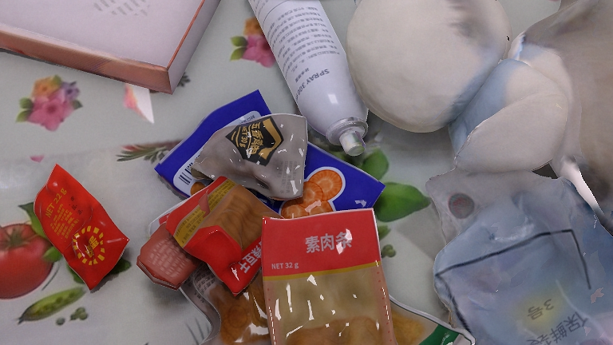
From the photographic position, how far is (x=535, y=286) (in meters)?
1.013

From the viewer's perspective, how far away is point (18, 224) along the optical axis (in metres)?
1.139

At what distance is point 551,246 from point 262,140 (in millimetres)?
230

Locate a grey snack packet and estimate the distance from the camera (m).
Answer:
[267,139], 1.087 m

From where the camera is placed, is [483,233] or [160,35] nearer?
[483,233]

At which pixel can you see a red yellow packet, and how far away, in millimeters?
(220,247), 1031 millimeters

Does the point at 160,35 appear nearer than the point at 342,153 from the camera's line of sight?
No

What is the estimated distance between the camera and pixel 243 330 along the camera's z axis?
1.036 m

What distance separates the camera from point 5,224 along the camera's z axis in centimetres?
114.1

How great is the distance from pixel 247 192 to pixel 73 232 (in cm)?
14.3

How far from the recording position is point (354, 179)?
3.551 ft

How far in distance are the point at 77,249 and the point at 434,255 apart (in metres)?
0.269

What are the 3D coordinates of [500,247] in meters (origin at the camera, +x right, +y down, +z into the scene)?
(0.138, 0.053, 1.031)

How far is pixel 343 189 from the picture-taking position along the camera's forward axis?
108.2 centimetres

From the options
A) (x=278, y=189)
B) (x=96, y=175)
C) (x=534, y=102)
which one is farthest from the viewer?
(x=96, y=175)

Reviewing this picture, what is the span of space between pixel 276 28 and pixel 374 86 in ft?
0.401

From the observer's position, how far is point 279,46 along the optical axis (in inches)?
44.51

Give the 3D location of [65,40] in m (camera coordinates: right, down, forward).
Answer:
(-0.204, -0.112, 1.219)

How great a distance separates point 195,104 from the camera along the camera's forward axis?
117.4cm
